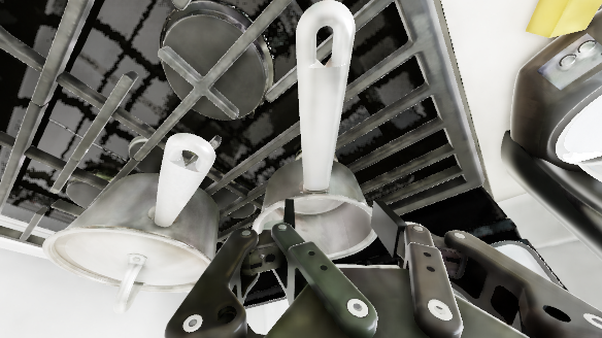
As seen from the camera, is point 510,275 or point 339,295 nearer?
point 339,295

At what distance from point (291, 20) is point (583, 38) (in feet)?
0.90

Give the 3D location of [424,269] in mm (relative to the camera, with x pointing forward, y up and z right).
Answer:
(84, -38, 46)

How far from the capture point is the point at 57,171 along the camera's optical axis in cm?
36.5

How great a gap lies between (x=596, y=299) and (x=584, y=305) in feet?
1.41

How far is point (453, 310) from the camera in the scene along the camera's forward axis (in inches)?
2.64

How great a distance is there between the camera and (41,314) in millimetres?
446

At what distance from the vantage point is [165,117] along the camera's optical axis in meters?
0.30

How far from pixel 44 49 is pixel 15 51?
0.137ft

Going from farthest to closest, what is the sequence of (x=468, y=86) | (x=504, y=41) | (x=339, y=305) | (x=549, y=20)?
(x=468, y=86) → (x=504, y=41) → (x=549, y=20) → (x=339, y=305)

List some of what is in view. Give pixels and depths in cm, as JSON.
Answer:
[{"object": "saucepan without lid", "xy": [335, 192], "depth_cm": 22.7}, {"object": "steel lid", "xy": [122, 250], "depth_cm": 22.8}, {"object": "silver pot", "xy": [121, 205], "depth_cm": 23.1}]

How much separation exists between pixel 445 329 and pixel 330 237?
0.28 meters

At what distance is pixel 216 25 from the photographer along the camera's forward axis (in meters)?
0.21

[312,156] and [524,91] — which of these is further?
[524,91]

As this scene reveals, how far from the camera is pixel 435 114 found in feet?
0.95

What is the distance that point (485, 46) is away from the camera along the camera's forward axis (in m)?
0.23

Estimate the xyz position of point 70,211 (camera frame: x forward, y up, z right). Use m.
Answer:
(0.341, -0.072, -0.386)

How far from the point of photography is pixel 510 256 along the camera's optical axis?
0.926 ft
